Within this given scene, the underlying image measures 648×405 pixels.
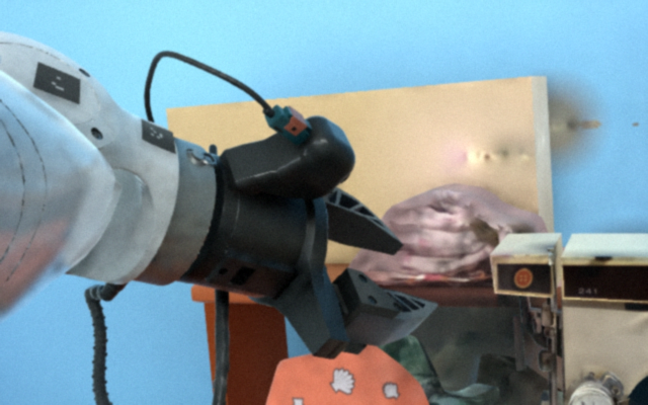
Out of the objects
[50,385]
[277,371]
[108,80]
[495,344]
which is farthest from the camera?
[50,385]

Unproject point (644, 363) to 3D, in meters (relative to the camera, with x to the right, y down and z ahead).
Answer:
(0.194, 0.098, 0.501)

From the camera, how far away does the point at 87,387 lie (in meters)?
1.250

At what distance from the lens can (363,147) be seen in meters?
0.868

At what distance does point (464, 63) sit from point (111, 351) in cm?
66.2

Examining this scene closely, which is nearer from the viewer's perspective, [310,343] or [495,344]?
[310,343]

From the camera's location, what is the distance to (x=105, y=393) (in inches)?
17.55

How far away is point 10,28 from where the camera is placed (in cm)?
120.9

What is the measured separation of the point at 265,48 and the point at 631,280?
2.224 feet

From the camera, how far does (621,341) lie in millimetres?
502

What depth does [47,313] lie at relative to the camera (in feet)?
4.130

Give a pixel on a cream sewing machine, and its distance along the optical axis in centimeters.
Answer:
(593, 329), 50.7 centimeters

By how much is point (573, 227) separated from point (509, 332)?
0.150 m

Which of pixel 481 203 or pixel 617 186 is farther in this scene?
pixel 617 186

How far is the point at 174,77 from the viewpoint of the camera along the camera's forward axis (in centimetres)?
112.2

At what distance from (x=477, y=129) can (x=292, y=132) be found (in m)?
0.449

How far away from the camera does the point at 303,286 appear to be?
437 mm

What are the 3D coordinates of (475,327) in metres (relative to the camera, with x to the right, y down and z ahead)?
(0.186, 0.153, 1.017)
